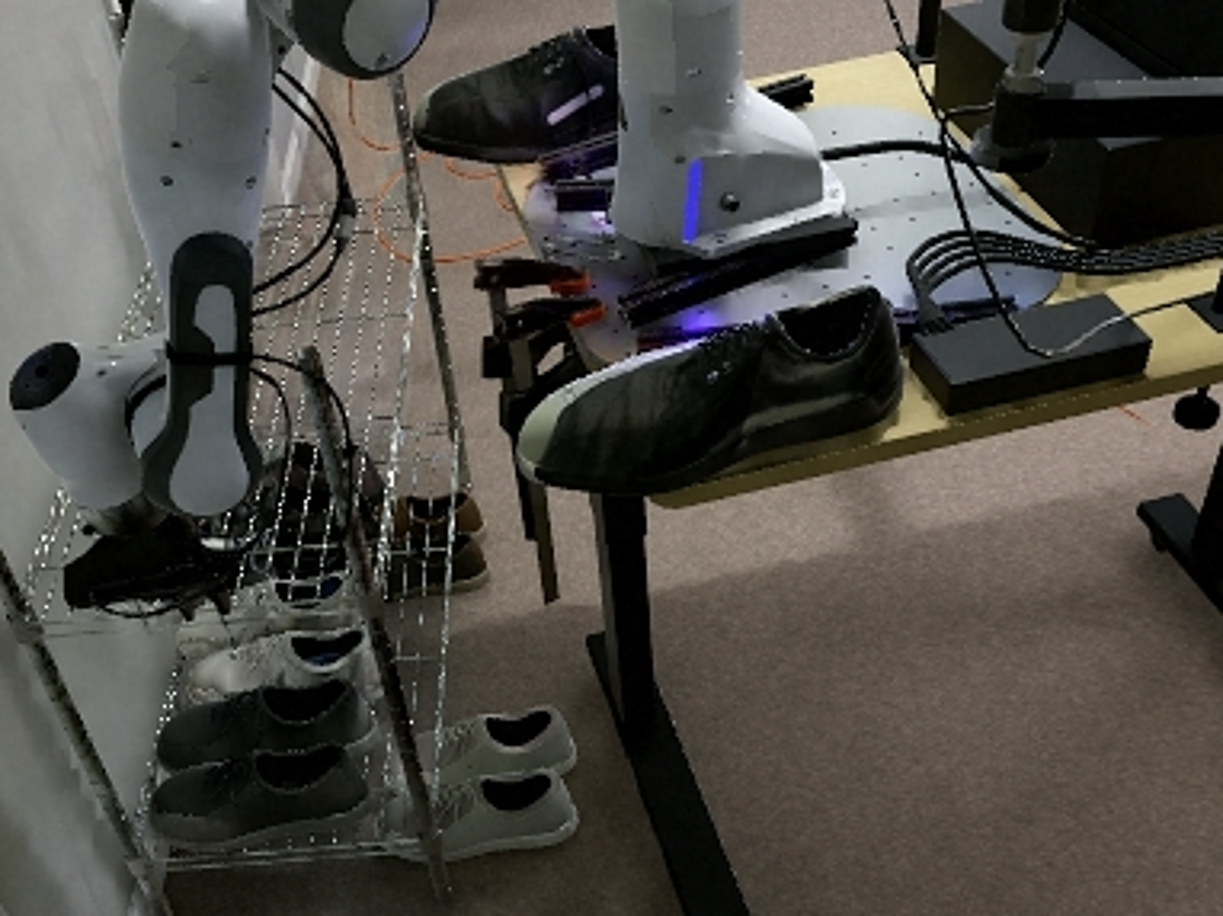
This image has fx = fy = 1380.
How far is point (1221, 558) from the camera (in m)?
2.084
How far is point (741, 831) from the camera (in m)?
1.928
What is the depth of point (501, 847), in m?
1.928
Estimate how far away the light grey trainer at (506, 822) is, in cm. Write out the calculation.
Real span ≈ 10.3 cm
Endpoints: (499, 775), (511, 848)
Span in the image = √((511 - 499)² + (848 - 775)²) = 74 px
Distance = focal length × real span / span in the image = 1380 × 10.3 / 74 = 192.1 cm
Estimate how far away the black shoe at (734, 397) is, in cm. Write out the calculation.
Real span ≈ 31.9 cm
Endpoints: (519, 468), (899, 343)
Span in the image = √((899 - 519)² + (468 - 343)²) = 400 px
Distance = focal length × real span / span in the image = 1380 × 31.9 / 400 = 110.1 cm
